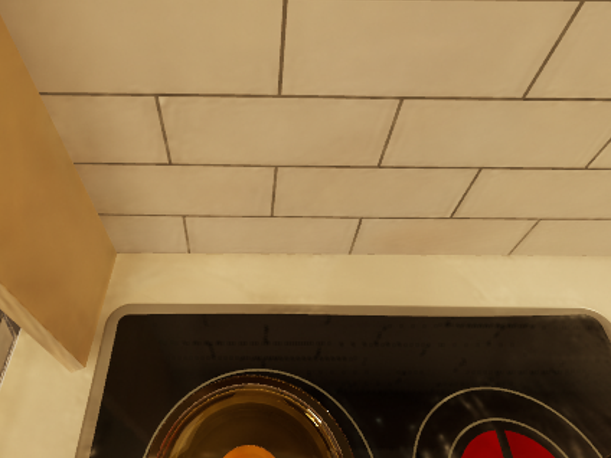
Seen from the camera, the spot at pixel (19, 114) lies at a depth of 144mm.
Comparing the spot at pixel (582, 159) with the spot at pixel (56, 169), the object at greater depth is the spot at pixel (582, 159).
The range from the camera to the spot at pixel (313, 193) is 217mm.
The estimated depth of the spot at pixel (118, 160) from the camera is 189mm.
